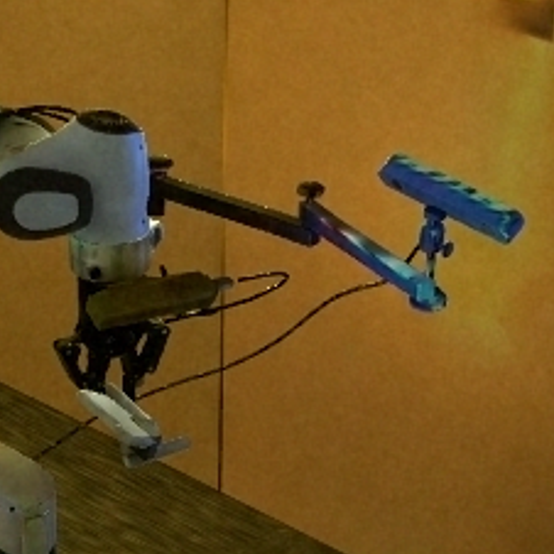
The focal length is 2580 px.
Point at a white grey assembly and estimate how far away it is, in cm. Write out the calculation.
Pixel: (111, 403)
Edge pixels: (76, 394), (164, 456)
Apparent span = sqrt((164 - 76)**2 + (456 - 394)**2) = 108 px
Physical span ~ 12.0 cm
Distance = focal length * physical span / apparent span = 2580 * 12.0 / 108 = 286.7 cm
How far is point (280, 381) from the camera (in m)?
4.548
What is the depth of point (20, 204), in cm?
274.0
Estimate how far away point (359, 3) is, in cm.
411.1
